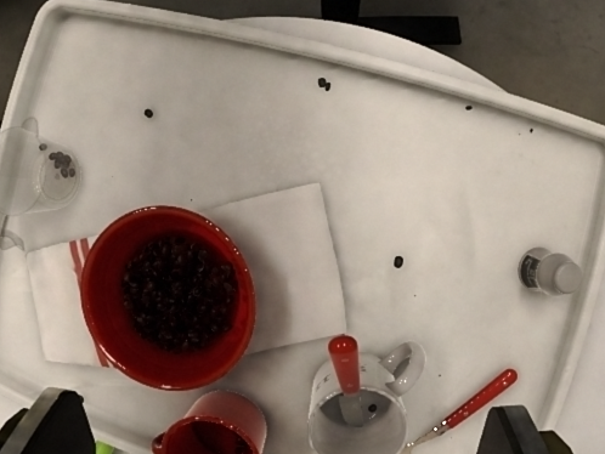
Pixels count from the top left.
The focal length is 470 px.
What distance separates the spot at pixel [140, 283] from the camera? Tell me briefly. Roughly 442 millimetres from the viewpoint.
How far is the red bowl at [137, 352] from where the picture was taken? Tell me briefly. Estimated at 419 millimetres.
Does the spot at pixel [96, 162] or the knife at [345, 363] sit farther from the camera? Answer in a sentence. The spot at pixel [96, 162] is further.
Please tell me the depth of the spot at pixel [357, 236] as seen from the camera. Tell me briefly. Around 435 millimetres.
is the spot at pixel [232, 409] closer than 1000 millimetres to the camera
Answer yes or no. yes
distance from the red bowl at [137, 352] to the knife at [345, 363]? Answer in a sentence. I'd say 233 millimetres.
